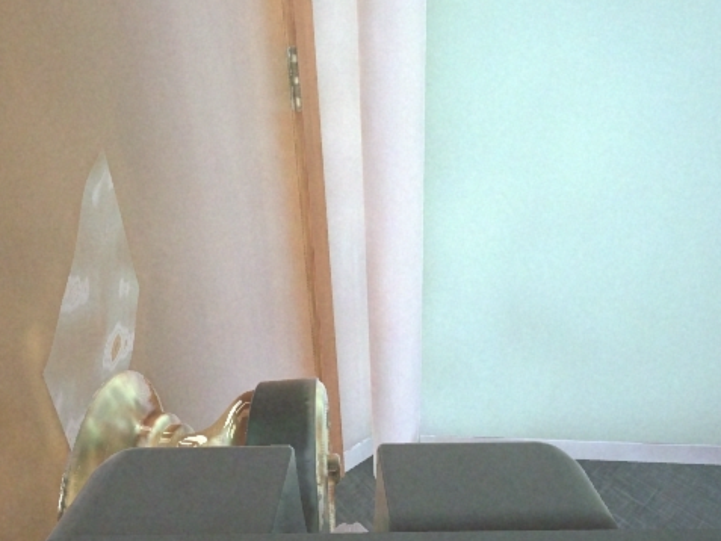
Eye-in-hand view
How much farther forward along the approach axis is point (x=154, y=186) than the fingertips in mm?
76
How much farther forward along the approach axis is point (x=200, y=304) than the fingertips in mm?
105
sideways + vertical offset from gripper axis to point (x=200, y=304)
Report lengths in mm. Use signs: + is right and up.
-74, +30
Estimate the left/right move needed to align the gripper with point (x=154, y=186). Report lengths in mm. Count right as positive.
-76
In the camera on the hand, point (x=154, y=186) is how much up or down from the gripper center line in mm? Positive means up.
+94
